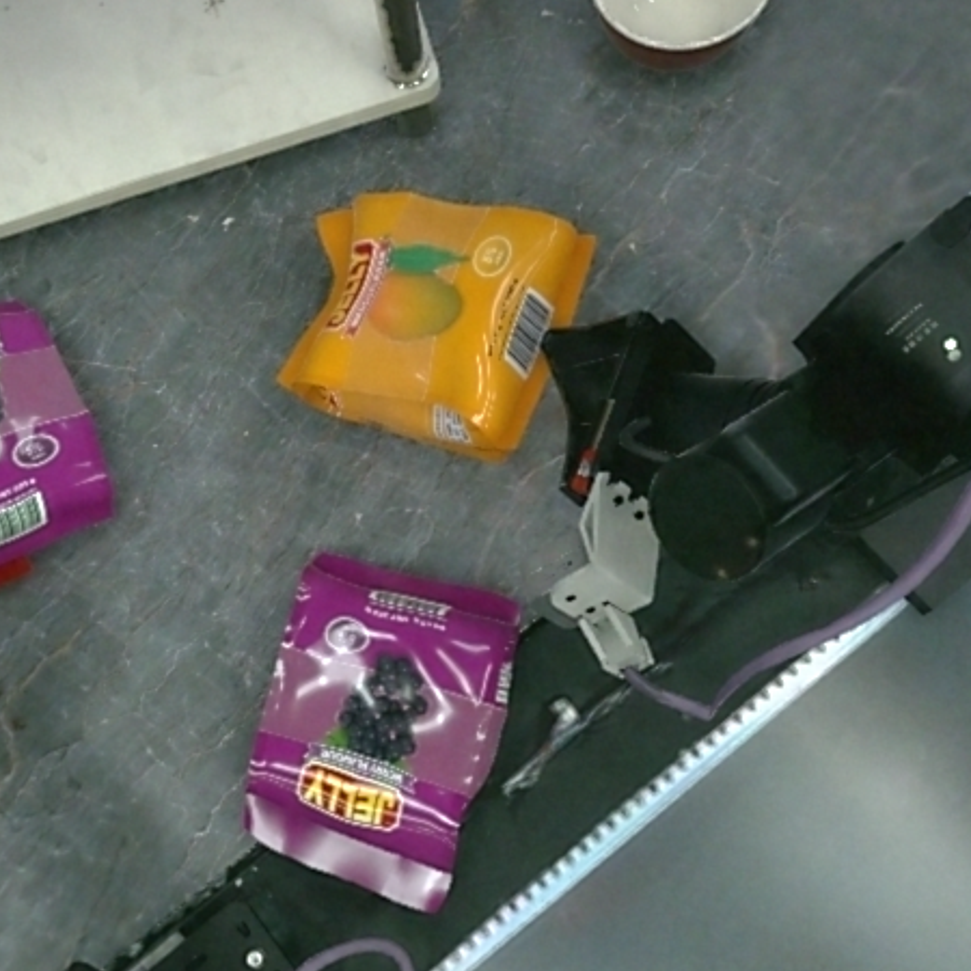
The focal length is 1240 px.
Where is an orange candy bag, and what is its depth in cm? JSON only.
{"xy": [408, 324], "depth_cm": 70.8}
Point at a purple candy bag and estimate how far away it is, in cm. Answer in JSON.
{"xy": [352, 672], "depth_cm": 73.1}
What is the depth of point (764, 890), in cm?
72.1
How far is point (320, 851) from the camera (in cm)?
74.2
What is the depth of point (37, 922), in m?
0.79
